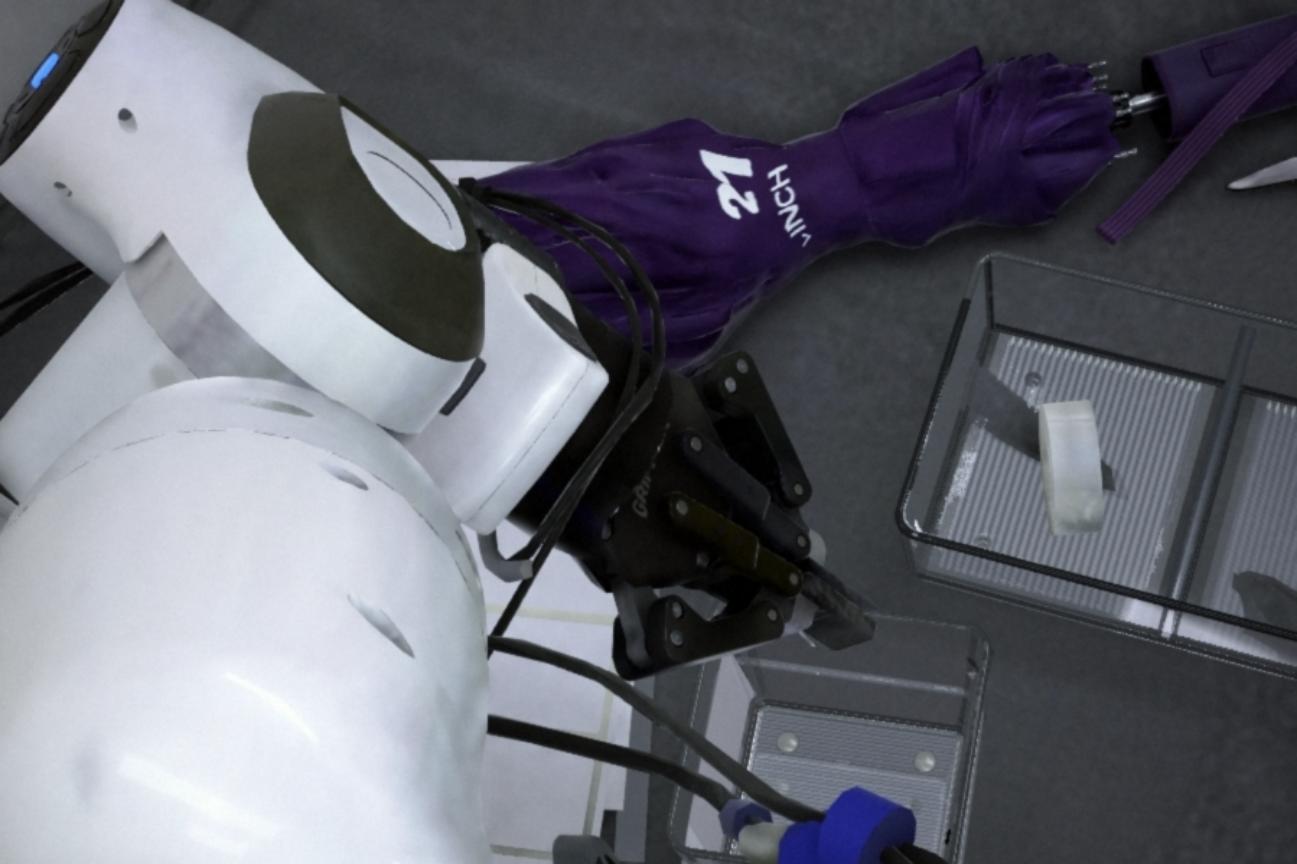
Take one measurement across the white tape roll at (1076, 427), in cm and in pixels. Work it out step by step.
Real size ~ 5.2 cm
Edges: (1065, 402), (1076, 533)
Size in pixels = sqrt((1076 - 1065)**2 + (533 - 402)**2) = 131 px
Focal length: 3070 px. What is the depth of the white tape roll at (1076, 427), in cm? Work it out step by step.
Depth = focal length * real size / size in pixels = 3070 * 5.2 / 131 = 121.9 cm
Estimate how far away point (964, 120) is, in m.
1.254
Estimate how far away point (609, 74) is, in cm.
135.3
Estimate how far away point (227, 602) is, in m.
0.556
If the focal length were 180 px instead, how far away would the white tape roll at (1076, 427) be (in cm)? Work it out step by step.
Depth = focal length * real size / size in pixels = 180 * 5.2 / 131 = 7.1 cm
